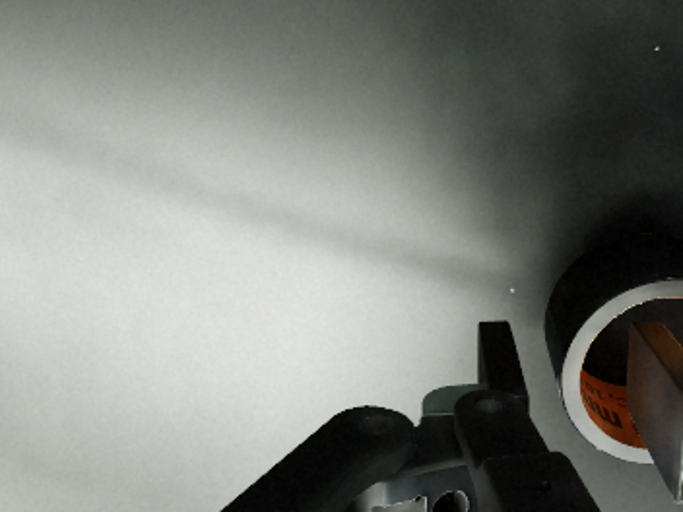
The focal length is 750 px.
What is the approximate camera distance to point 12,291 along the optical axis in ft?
0.637

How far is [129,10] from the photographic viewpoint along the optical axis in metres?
0.165

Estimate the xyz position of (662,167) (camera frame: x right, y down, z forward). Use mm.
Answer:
(74, -20, 164)

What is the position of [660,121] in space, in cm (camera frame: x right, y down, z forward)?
(7.2, -3.0, 16.0)

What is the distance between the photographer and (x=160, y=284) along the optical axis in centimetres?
18.9

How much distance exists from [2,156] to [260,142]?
0.190 feet

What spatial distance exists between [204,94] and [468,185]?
0.204ft

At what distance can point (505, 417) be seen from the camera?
0.115 meters

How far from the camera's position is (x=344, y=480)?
104mm

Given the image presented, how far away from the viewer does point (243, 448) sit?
0.206 m

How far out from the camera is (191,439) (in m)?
0.206

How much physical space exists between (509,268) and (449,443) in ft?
0.224

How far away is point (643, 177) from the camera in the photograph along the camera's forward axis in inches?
6.52

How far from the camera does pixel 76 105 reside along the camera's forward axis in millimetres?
174

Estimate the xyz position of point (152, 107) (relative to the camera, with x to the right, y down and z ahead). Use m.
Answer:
(-0.041, -0.033, 0.172)
